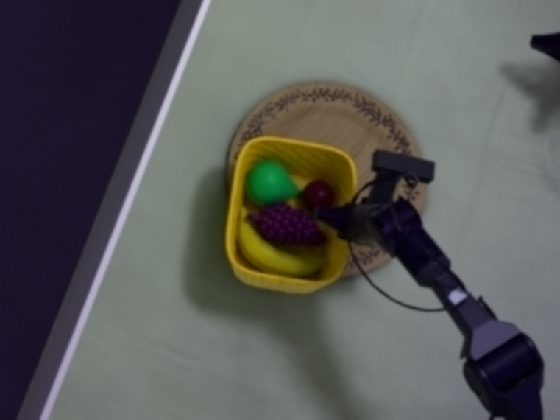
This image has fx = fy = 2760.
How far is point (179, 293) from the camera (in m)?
4.160
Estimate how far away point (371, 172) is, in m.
4.269
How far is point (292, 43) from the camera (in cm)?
431.5
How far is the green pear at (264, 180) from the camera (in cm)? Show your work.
Physical size ≈ 7.1 cm
Opposite edges: (252, 166), (282, 201)
Size in pixels = √((282 - 252)² + (201 - 166)²) = 46 px
Depth = focal length · physical size / size in pixels = 2760 · 7.1 / 46 = 426.0 cm
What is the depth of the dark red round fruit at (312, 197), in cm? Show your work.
Physical size ≈ 5.1 cm
Opposite edges: (301, 202), (333, 189)
Size in pixels = √((333 - 301)² + (202 - 189)²) = 35 px
Depth = focal length · physical size / size in pixels = 2760 · 5.1 / 35 = 402.2 cm
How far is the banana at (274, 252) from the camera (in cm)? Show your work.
Physical size ≈ 12.5 cm
Opposite edges: (237, 229), (308, 273)
Size in pixels = √((308 - 237)² + (273 - 229)²) = 84 px
Depth = focal length · physical size / size in pixels = 2760 · 12.5 / 84 = 410.7 cm
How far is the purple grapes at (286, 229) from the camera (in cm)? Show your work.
Physical size ≈ 5.9 cm
Opposite edges: (285, 244), (289, 204)
Size in pixels = √((289 - 285)² + (244 - 204)²) = 40 px
Depth = focal length · physical size / size in pixels = 2760 · 5.9 / 40 = 407.1 cm
